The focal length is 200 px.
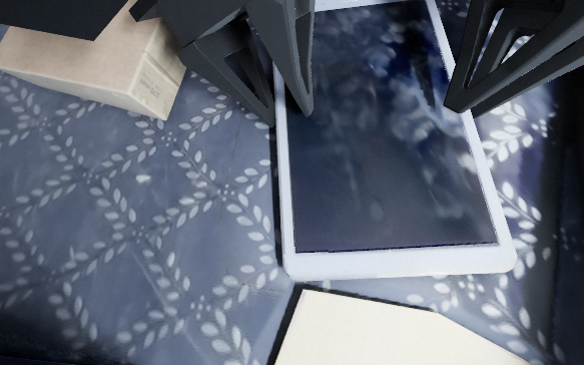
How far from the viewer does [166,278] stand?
5.95 inches

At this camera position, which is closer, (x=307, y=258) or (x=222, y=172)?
(x=307, y=258)

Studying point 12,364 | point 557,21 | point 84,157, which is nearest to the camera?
point 557,21

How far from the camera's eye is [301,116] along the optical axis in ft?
0.54

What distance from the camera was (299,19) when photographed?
132mm

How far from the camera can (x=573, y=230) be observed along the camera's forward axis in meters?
0.15

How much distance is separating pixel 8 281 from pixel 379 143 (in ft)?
1.01

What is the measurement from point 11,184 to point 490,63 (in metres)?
0.41

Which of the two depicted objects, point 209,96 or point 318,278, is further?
point 209,96

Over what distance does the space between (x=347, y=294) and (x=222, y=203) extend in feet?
0.38

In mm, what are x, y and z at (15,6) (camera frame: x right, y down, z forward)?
(-75, -48, 51)

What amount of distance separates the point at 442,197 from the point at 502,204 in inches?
1.92

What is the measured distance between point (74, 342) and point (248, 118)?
21.1cm

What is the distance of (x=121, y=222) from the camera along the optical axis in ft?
0.54

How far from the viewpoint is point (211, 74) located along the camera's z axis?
12.6 centimetres

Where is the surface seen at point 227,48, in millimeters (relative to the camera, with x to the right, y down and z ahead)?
(-44, -91, 131)

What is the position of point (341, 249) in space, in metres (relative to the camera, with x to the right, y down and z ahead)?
(0.034, 0.046, 0.143)

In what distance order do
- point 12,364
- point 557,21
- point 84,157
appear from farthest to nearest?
point 84,157
point 12,364
point 557,21

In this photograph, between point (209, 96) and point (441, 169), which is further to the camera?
point (209, 96)

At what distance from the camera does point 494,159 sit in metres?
0.16

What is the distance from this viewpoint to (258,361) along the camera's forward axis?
0.451ft

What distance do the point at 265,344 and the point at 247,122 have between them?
0.17 meters

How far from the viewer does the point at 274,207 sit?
6.33 inches
